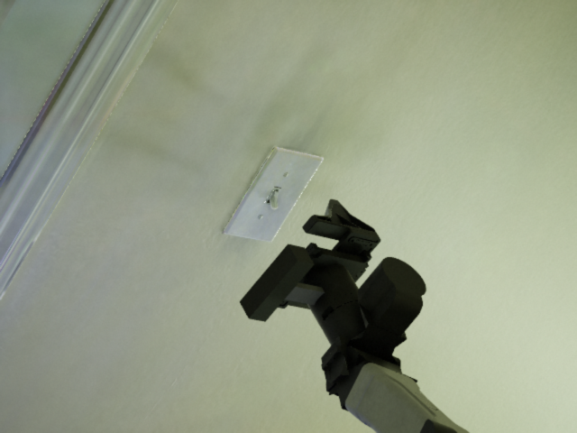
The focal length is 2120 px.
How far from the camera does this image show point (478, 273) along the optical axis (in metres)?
2.771

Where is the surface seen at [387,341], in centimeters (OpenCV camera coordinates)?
(10.4, 13.1, 222.9)

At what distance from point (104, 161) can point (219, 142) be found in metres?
0.146

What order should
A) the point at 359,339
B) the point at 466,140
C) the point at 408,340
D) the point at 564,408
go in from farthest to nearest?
1. the point at 564,408
2. the point at 408,340
3. the point at 466,140
4. the point at 359,339

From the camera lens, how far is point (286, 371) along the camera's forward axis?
2677 mm

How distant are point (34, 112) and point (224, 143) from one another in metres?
0.262

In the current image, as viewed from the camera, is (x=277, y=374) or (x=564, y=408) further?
(x=564, y=408)

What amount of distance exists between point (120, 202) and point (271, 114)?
19.8 centimetres

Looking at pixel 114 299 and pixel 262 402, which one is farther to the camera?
pixel 262 402

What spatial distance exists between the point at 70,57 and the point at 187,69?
5.90 inches

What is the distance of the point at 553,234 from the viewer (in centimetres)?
280.6

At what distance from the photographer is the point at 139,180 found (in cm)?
232.1

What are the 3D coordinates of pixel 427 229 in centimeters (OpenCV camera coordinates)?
(17.5, 1.6, 265.4)

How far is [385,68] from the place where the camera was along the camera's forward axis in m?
2.421

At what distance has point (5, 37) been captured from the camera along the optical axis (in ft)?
6.865

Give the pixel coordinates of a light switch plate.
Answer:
(281,173)

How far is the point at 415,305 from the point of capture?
220.8 centimetres

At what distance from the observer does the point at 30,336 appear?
7.816 feet
